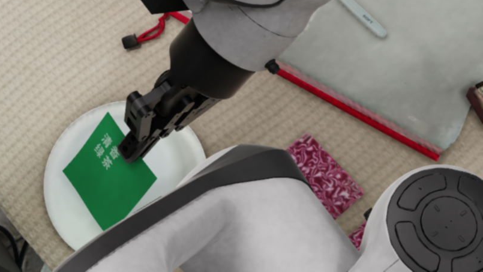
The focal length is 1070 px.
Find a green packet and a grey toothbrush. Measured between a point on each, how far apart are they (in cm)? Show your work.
Green packet: at (101, 171), depth: about 106.2 cm
Grey toothbrush: at (379, 30), depth: about 111.8 cm
Offset across the image: about 32.0 cm
Depth offset = 111.8 - 106.2 = 5.6 cm
Straight-line distance = sqrt(offset across the image^2 + depth offset^2) = sqrt(32.0^2 + 5.6^2) = 32.5 cm
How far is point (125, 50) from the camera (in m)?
1.157
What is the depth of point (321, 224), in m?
0.653
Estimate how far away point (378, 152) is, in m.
1.088
